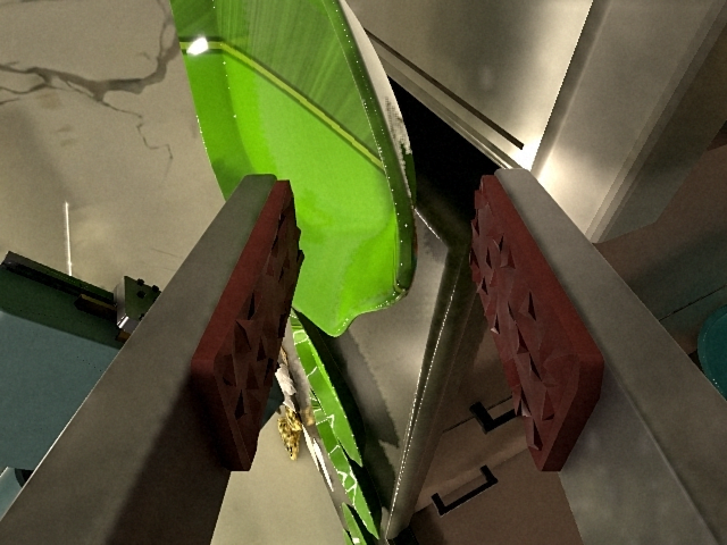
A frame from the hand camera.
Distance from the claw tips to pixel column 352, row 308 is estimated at 3.3 centimeters.
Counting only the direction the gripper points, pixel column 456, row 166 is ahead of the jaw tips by 18.3 centimeters.
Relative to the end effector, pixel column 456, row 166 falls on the right.
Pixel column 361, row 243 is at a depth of 12.8 centimeters.
